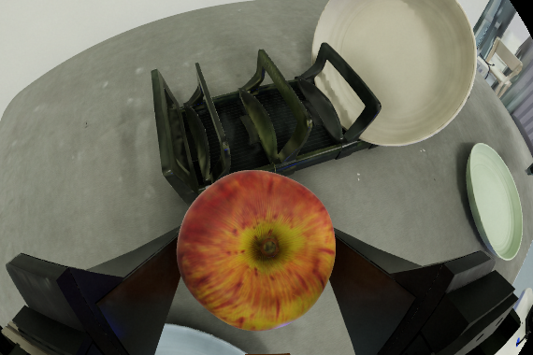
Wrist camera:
how far from the black plate rack @ (221, 137) are the gripper tips right now
(in centimetres) about 7.1 cm
I want to know the distance between the gripper fingertips and the green plate @ (487, 178). (in centimetres) about 42.0 cm
